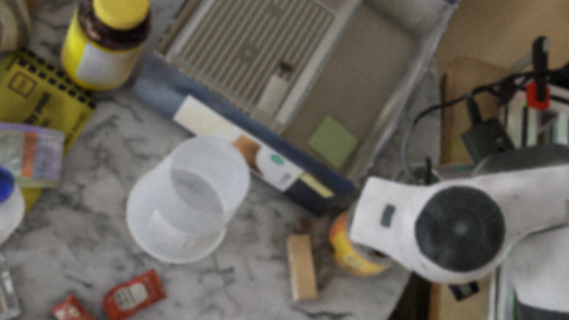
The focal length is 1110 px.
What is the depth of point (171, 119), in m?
1.29
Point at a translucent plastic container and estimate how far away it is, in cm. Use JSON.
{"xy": [209, 186], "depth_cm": 113.1}
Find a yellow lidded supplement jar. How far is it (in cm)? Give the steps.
Position in the image: (90, 41)
Opposite edges: (70, 27), (136, 58)
Span in pixels = √((136 − 70)² + (58 − 27)²) = 73 px
Real span ≈ 7.8 cm
Depth = focal length × real span ÷ span in pixels = 1110 × 7.8 ÷ 73 = 118.6 cm
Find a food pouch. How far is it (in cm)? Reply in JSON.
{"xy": [20, 156], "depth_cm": 118.1}
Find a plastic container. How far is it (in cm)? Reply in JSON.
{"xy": [249, 44], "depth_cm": 136.0}
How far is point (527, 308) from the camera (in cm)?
91.4
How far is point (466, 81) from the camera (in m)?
1.50
